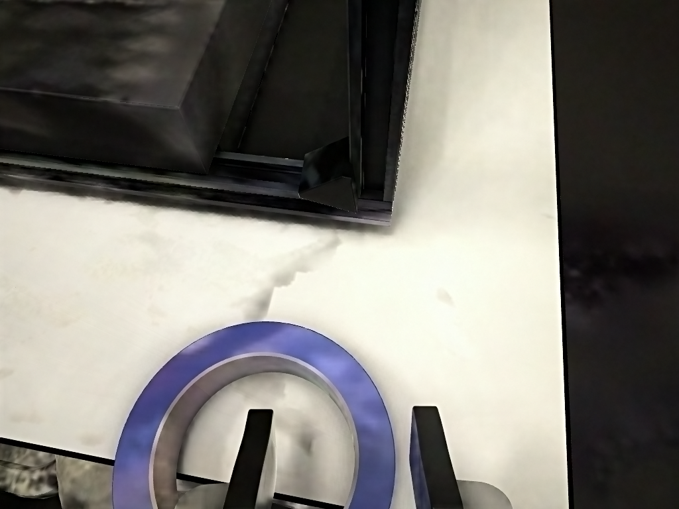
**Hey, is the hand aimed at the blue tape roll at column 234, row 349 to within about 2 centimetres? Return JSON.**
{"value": false}

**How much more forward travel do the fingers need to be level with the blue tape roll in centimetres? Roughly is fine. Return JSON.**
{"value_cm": 5}

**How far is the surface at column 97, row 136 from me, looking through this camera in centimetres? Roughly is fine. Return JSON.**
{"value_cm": 22}

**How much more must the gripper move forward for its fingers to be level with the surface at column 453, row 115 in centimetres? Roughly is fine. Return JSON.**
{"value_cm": 18}

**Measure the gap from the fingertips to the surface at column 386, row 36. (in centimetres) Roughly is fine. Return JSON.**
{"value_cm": 12}

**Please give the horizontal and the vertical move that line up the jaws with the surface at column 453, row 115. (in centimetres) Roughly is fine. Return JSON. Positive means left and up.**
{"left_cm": -7, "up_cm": 8}

